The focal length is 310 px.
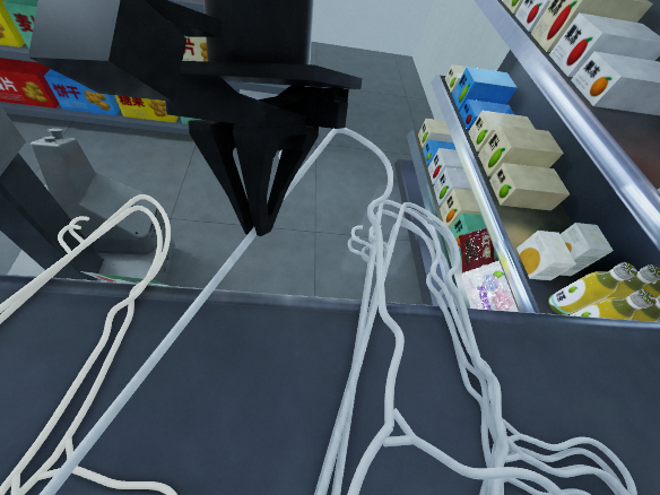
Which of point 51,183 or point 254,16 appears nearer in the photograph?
point 254,16

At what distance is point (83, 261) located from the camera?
1029mm

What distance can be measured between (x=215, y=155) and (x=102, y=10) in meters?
0.088

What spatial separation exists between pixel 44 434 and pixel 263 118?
25.9 cm

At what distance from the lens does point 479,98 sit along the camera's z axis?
4.874ft

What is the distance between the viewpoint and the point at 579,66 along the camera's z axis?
3.092ft

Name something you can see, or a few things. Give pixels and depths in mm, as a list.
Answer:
- carton (483, 130): 1322 mm

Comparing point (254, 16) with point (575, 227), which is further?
point (575, 227)

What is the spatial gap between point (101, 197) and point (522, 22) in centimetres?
163.1

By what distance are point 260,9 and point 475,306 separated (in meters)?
1.240

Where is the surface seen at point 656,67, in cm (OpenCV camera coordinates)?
(83.6, -46.5, 89.7)

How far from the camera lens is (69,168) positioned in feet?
3.170

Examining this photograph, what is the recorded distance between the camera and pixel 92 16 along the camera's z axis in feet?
0.292

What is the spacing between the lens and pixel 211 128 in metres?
0.163

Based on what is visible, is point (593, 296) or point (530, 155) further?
point (530, 155)

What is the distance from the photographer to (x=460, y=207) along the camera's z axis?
1422 millimetres

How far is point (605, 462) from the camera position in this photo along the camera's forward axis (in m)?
0.265

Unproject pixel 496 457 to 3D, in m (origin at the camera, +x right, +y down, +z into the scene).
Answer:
(0.125, 0.161, 0.242)
